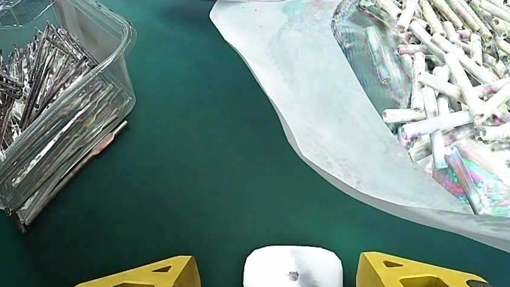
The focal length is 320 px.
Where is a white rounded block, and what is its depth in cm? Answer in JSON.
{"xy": [278, 278], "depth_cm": 10.4}
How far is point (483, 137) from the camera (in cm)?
10.7
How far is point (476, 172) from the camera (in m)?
0.116
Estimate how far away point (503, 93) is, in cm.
10.9
